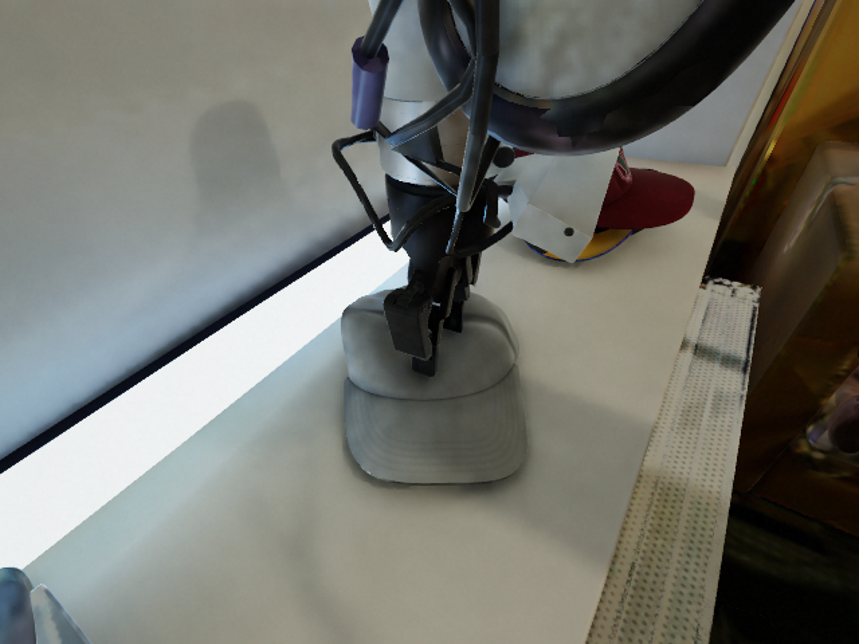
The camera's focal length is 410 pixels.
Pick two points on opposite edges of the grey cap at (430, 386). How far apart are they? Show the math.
Physical size ≈ 17.5 cm
Opposite edges: (343, 389), (520, 384)
Size in pixels = √((520 - 343)² + (389 - 384)²) = 177 px
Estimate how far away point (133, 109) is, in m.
0.305
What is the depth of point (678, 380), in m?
0.612
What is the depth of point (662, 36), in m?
0.097
